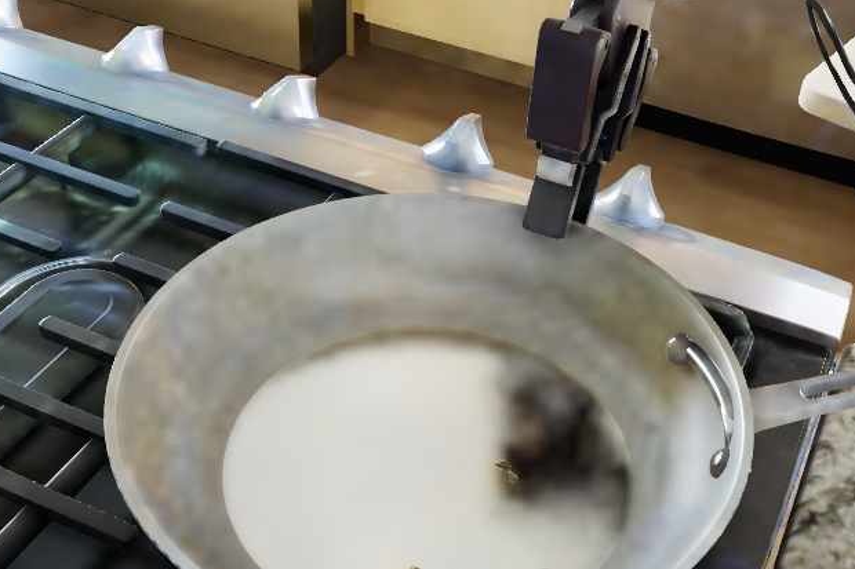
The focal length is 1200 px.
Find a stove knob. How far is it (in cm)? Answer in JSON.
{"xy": [152, 61], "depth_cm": 83.3}
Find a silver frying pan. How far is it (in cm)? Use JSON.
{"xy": [439, 358], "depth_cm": 59.0}
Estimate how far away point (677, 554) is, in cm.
48.0
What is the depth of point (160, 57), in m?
0.844
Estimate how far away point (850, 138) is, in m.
2.269
